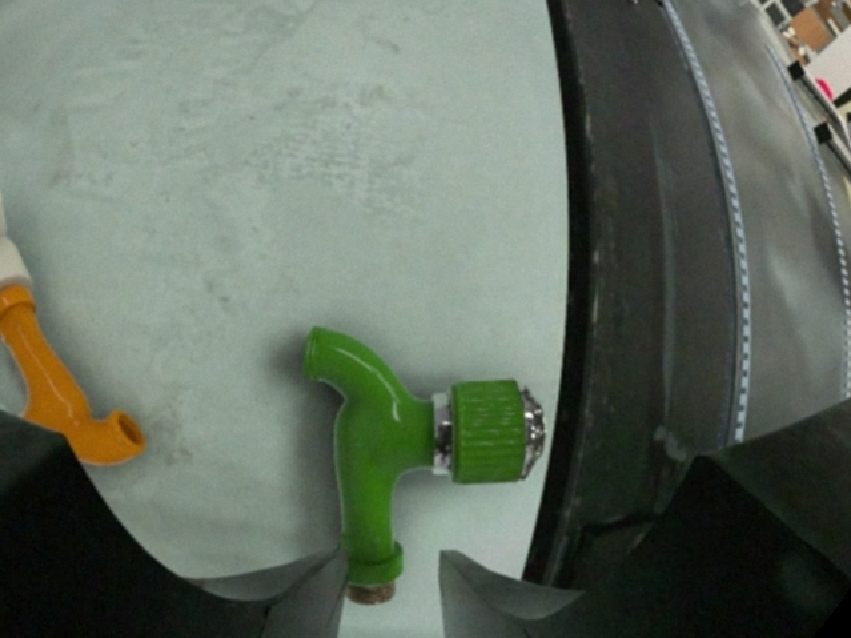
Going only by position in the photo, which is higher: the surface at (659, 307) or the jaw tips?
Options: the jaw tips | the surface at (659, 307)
the surface at (659, 307)
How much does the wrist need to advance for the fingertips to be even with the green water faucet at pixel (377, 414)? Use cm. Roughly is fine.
3 centimetres
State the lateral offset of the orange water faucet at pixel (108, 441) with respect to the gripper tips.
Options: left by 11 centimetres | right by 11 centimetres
left by 11 centimetres
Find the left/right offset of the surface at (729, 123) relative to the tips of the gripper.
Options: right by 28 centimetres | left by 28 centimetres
right by 28 centimetres
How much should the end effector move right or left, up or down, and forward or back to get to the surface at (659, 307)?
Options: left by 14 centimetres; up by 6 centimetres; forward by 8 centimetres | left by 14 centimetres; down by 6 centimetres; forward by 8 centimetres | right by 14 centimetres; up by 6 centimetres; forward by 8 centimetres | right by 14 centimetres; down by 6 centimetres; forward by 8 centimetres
right by 14 centimetres; up by 6 centimetres; forward by 8 centimetres
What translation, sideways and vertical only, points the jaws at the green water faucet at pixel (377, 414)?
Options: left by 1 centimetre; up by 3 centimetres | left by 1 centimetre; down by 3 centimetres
left by 1 centimetre; up by 3 centimetres
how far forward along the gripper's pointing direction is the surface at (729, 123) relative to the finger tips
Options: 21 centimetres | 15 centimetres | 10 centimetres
15 centimetres
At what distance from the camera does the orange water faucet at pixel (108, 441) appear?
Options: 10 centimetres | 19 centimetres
10 centimetres
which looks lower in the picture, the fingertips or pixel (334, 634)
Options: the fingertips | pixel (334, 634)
pixel (334, 634)
